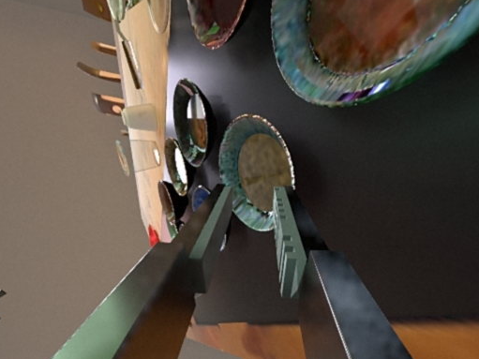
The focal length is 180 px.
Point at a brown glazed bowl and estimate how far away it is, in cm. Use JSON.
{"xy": [174, 202], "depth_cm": 30.7}
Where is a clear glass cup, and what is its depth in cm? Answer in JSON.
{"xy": [146, 154], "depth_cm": 39.4}
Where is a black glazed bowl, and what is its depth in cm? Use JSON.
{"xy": [193, 104], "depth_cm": 20.0}
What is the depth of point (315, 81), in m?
0.09
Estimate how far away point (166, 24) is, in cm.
22.5
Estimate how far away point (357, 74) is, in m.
0.08
